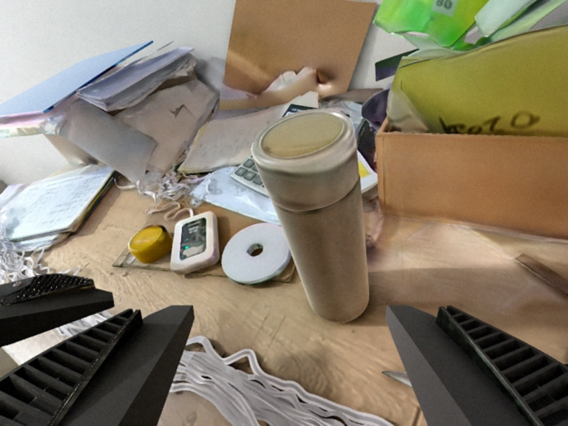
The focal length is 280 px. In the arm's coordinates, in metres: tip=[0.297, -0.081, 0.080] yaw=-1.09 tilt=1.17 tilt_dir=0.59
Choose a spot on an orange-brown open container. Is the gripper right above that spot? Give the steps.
Orange-brown open container: at (470, 177)
Going straight down, the gripper lands at: (330, 378)
Error right in the image: about 0.164 m
Error up in the image: about 0.144 m
Image right, in the arm's axes = (cos(yaw), sin(yaw)) = (cos(-1.09), sin(-1.09)) = (0.462, -0.887)
Image up, in the arm's axes = (-sin(yaw), cos(yaw)) = (0.887, 0.462)
Move = error right * image right + error up * image up = 0.164 * (0.462, -0.887) + 0.144 * (0.887, 0.462) = (0.203, -0.079) m
Goal = tip + move = (0.297, -0.081) + (0.203, -0.079) = (0.500, -0.160) m
Length of the move = sqrt(0.203^2 + (-0.079)^2) = 0.218 m
Lined up (within 0.02 m)? 0.218 >= 0.02, so no
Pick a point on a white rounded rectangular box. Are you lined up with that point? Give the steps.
White rounded rectangular box: at (191, 253)
Going straight down, the gripper lands at: (330, 378)
Error right in the image: about -0.159 m
Error up in the image: about 0.153 m
Image right, in the arm's axes = (cos(yaw), sin(yaw)) = (cos(-1.09), sin(-1.09)) = (0.462, -0.887)
Image up, in the arm's axes = (-sin(yaw), cos(yaw)) = (0.887, 0.462)
Move = error right * image right + error up * image up = -0.159 * (0.462, -0.887) + 0.153 * (0.887, 0.462) = (0.062, 0.212) m
Goal = tip + move = (0.297, -0.081) + (0.062, 0.212) = (0.359, 0.131) m
Length of the move = sqrt(0.062^2 + 0.212^2) = 0.221 m
Lined up (within 0.02 m)? 0.221 >= 0.02, so no
